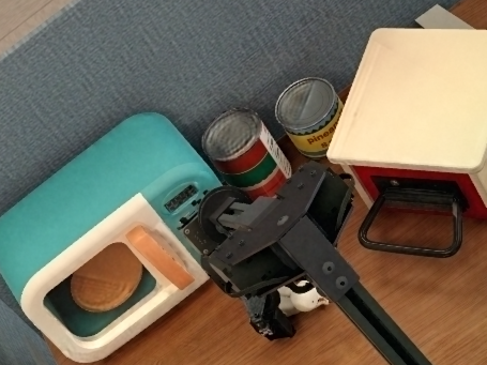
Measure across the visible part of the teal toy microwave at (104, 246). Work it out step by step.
Actual size ~ 21.6 cm
Edge pixels: (23, 310), (208, 166)
Size in the image = sqrt((208 - 23)**2 + (310 - 166)**2) = 234 px
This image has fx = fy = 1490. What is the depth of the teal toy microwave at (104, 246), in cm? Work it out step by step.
Depth = focal length * actual size / size in the image = 1490 * 21.6 / 234 = 137.5 cm
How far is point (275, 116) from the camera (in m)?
1.534
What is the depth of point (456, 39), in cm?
135.6
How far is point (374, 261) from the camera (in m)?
1.387
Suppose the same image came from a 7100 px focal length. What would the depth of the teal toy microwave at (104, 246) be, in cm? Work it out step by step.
Depth = focal length * actual size / size in the image = 7100 * 21.6 / 234 = 655.4 cm
